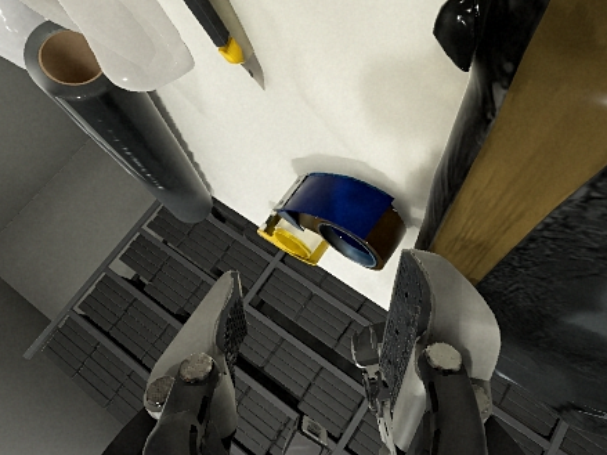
Please report the distance between the lens and the surface at (130, 155).
54 centimetres or so.
Can you tell how far the brown tape roll at (380, 241) is from the camera?
Approximately 32 centimetres.
Let me know how far beyond the blue tape dispenser at (367, 205) the black stretch film roll at (46, 53) sits along the viewing direction.
Around 10 centimetres, I think.
Okay, how far behind the surface at (570, 152) does the surface at (210, 49) sit?
by 20 centimetres
When you look at this picture and think about how far things are from the camera, which would you say is nearer, the surface at (396, 336) or the surface at (194, 156)?
The surface at (396, 336), by the look of it.
Quick one: depth of the surface at (531, 140)?
I'd say 13 centimetres.
